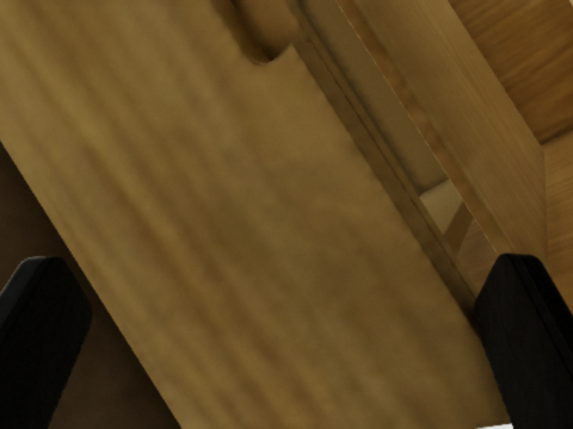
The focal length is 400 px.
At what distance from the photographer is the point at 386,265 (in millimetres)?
91

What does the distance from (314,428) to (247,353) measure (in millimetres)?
29

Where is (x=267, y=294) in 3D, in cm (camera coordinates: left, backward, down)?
(0.5, -11.3, 2.2)

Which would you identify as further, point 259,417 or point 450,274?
point 259,417

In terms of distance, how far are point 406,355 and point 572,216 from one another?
0.454ft

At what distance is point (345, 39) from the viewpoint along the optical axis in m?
0.367

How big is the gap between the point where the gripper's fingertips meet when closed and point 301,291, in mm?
19

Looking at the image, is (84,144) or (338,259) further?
(84,144)

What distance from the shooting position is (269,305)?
0.114 meters

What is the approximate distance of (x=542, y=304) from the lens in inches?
2.59

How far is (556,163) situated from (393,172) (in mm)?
256

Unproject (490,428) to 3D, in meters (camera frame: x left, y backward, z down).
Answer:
(-0.193, -0.379, 0.203)

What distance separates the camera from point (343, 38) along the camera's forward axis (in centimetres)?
36.8

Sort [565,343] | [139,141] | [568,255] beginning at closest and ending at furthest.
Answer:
[565,343]
[139,141]
[568,255]

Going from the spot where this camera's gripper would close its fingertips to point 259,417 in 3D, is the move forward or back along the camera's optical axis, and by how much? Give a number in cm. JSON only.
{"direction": "forward", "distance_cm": 3.8}

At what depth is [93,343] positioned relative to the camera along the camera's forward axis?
0.571 feet

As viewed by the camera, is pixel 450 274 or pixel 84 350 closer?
pixel 450 274

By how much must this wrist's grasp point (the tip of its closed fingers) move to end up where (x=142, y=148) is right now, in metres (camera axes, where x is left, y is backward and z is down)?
(0.042, -0.026, -0.025)

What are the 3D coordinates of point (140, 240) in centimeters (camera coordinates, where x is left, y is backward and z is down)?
(4.8, -13.5, 0.8)

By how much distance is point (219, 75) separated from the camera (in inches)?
3.87

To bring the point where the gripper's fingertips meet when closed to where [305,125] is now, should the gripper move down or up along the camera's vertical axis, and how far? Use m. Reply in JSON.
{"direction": "up", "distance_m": 0.026}

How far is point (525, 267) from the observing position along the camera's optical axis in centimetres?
7.2

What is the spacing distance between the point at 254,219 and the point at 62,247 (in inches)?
4.73

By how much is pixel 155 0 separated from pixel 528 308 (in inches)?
4.18

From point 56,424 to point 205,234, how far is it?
0.102 m

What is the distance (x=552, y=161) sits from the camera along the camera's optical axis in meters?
0.299

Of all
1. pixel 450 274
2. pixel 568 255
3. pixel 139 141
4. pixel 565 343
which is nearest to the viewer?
pixel 565 343
